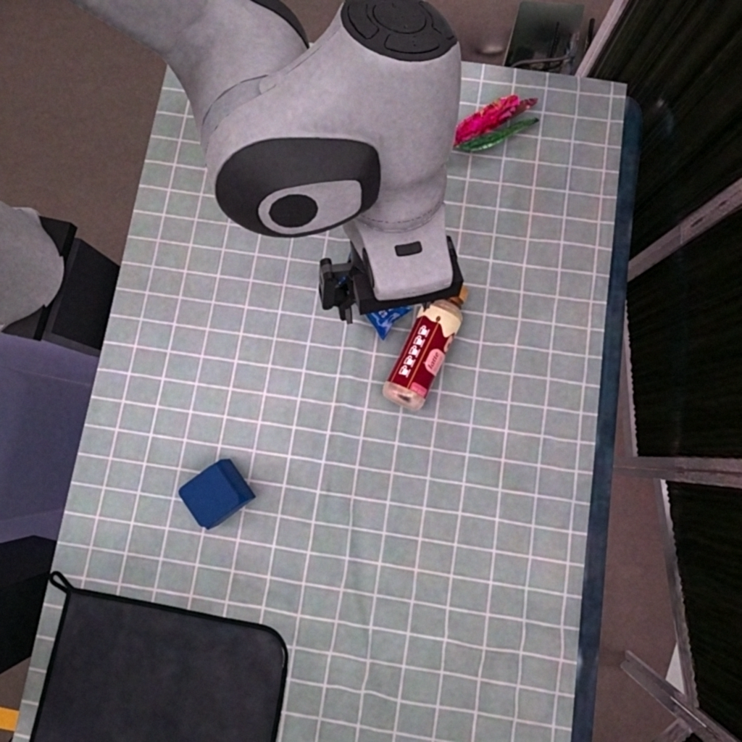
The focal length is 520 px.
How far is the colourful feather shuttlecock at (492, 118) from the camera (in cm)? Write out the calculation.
Real size ≈ 5.2 cm
Edge pixels: (485, 105), (504, 139)
Size in the image = √((504 - 485)² + (139 - 105)²) = 39 px
Depth = focal length × real size / size in the image = 520 × 5.2 / 39 = 69.3 cm
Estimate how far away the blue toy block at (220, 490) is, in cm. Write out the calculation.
Real size ≈ 7.8 cm
Edge pixels: (189, 512), (241, 476)
Size in the image = √((241 - 189)² + (512 - 476)²) = 63 px
Depth = focal length × real size / size in the image = 520 × 7.8 / 63 = 64.4 cm
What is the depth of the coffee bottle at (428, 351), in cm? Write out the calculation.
Real size ≈ 5.4 cm
Edge pixels: (405, 340), (444, 358)
Size in the image = √((444 - 405)² + (358 - 340)²) = 43 px
Depth = focal length × real size / size in the image = 520 × 5.4 / 43 = 65.3 cm
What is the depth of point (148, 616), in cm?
66.0
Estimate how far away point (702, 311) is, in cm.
101.7
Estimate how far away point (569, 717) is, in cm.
63.2
